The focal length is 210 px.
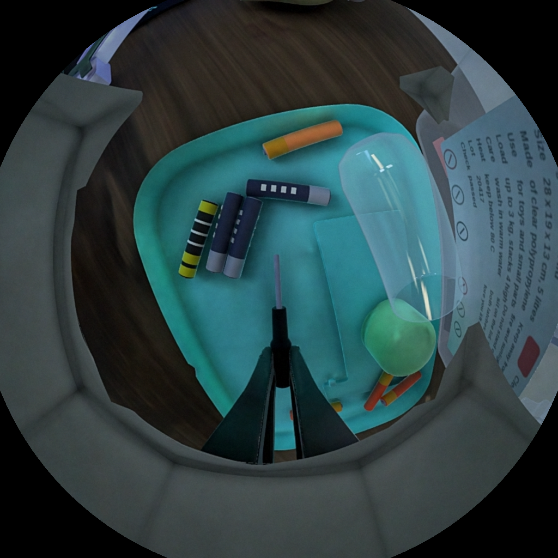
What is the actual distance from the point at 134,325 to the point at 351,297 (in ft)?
0.510

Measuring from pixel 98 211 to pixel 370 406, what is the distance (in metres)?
0.261

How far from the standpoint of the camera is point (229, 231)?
102mm

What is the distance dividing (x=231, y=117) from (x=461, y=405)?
141mm

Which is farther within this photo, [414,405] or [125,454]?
[414,405]

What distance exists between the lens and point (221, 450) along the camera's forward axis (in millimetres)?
42

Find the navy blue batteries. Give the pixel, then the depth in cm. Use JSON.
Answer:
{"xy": [244, 231], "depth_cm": 10.2}

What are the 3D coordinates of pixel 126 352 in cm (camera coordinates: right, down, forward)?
(-13.0, 6.2, 13.5)

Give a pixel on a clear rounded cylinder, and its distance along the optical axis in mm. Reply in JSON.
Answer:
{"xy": [422, 248], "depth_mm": 69}

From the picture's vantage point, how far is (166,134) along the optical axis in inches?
3.68

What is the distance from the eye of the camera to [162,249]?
0.361ft

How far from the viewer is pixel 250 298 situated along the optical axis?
0.399 feet

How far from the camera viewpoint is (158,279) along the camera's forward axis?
104 mm

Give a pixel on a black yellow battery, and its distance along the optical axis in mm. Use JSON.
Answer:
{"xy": [202, 217], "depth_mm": 98}

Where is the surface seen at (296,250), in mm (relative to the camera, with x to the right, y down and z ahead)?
(10, -16, 115)

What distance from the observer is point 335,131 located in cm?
8.6

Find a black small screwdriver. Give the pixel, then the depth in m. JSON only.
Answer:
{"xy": [282, 355], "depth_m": 0.095}

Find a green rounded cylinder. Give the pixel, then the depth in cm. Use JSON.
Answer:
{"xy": [399, 340], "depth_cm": 9.1}

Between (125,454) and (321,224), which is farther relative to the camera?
(321,224)

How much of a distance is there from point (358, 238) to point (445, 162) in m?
0.064

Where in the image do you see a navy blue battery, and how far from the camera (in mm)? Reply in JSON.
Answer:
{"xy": [215, 266], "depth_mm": 106}

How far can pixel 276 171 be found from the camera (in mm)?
102

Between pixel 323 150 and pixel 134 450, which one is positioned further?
pixel 323 150
